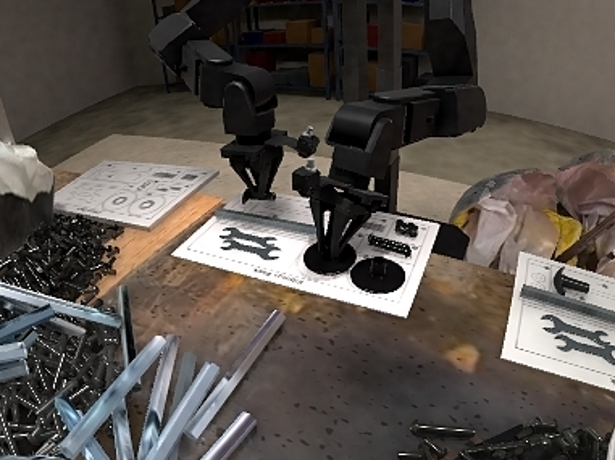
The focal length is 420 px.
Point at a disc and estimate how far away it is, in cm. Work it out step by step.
Position in the image: (323, 262)
Endpoints: (303, 257), (356, 257)
Size in the image = 356 - 303 = 53 px
Actual size ≈ 7.4 cm
Depth = focal length * actual size / size in the image = 420 * 7.4 / 53 = 58.6 cm
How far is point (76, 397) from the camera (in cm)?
40.9
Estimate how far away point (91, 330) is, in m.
0.498
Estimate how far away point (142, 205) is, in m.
0.742
